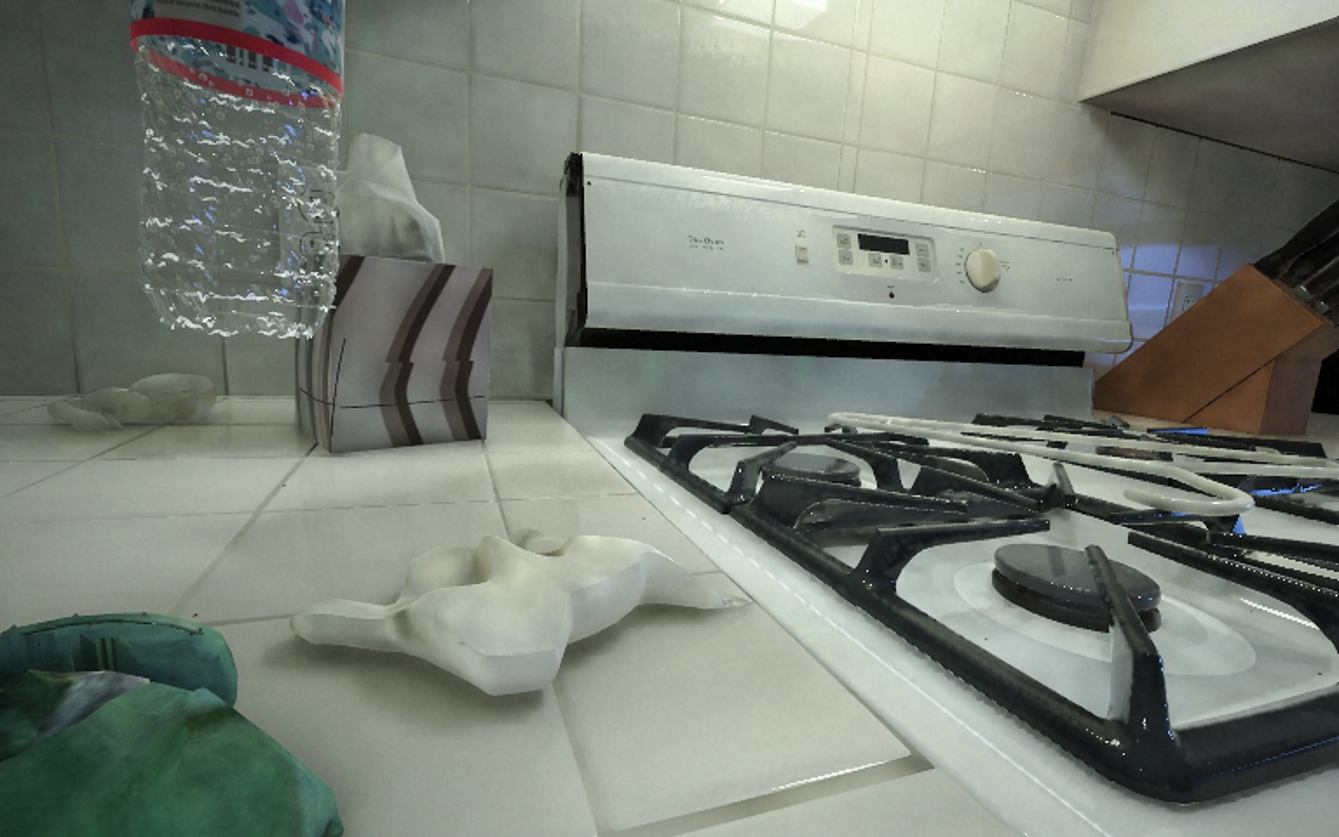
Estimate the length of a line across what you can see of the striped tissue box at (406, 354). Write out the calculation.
Real size ≈ 14.2 cm
Edge pixels: (295, 351), (489, 357)
Size in pixels = √((489 - 295)² + (357 - 351)²) = 194 px
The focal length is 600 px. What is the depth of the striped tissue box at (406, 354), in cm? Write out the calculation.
Depth = focal length · real size / size in pixels = 600 · 14.2 / 194 = 43.9 cm
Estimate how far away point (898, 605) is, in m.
0.227
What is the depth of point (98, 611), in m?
0.190
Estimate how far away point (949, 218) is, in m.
0.709
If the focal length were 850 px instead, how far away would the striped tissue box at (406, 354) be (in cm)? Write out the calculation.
Depth = focal length · real size / size in pixels = 850 · 14.2 / 194 = 62.2 cm
